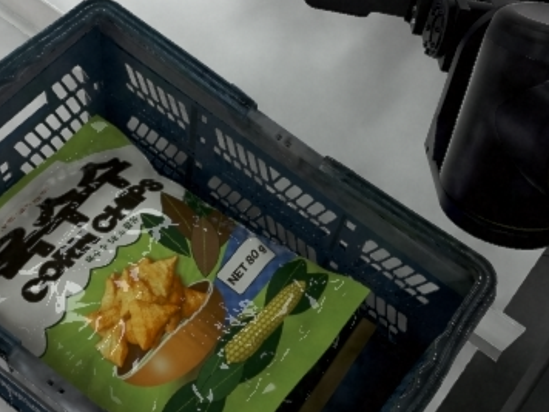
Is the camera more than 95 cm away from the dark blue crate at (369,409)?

no

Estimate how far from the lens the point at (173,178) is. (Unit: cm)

67.0

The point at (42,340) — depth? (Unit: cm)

53.0

